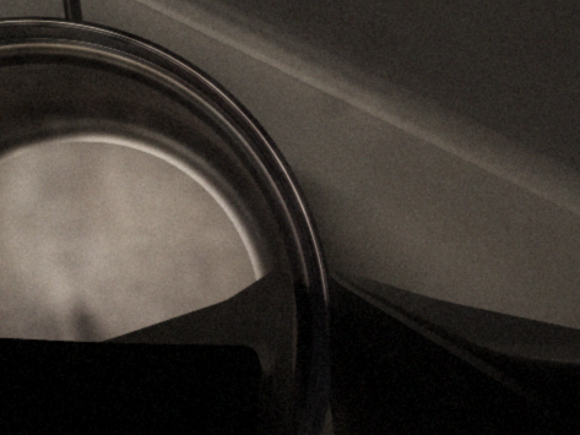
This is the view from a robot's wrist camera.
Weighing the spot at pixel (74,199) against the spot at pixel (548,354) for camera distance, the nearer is the spot at pixel (548,354).
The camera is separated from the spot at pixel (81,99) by 12.7 cm.
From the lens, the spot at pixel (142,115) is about 12.8 cm away.
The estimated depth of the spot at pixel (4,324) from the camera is 12.7 cm.
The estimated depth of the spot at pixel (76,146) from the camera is 13.1 cm.
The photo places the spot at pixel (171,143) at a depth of 13.0 cm.
